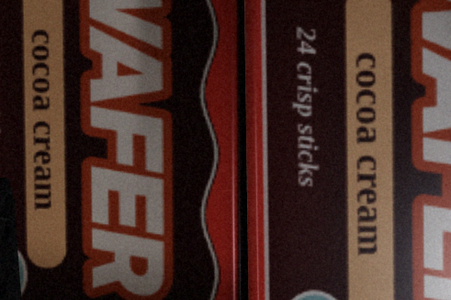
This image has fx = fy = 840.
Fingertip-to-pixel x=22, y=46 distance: 14 centimeters.
